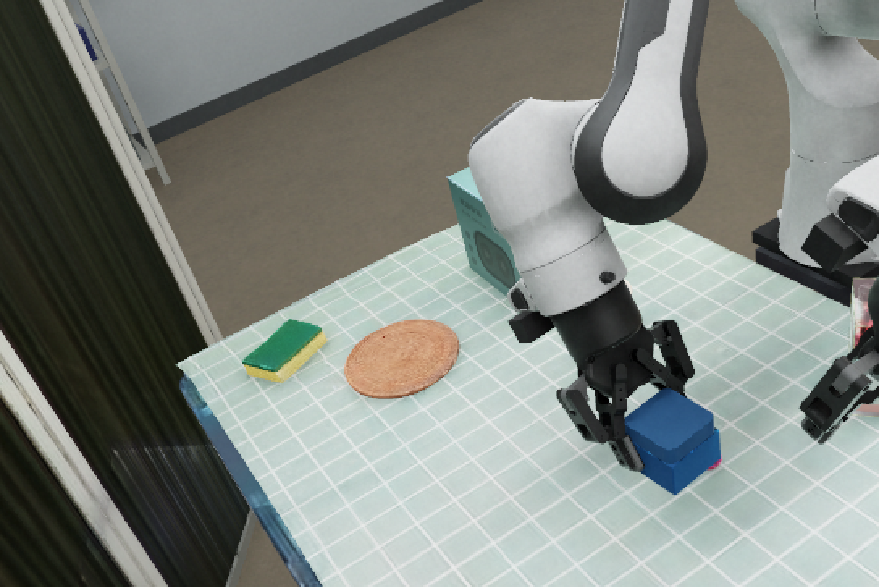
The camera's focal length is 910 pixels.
how wide the blue box @ [690, 443] is?
A. 108mm
B. 76mm
C. 219mm
D. 154mm
=> B
Does the reddish-brown disc @ [380, 371] or the blue box @ [690, 443] sit farther from the camera?
A. the reddish-brown disc
B. the blue box
=> A
Tell me the distance between the blue box @ [690, 443] and the reddish-brown disc @ [380, 371].
A. 225mm
B. 103mm
C. 492mm
D. 47mm
=> C
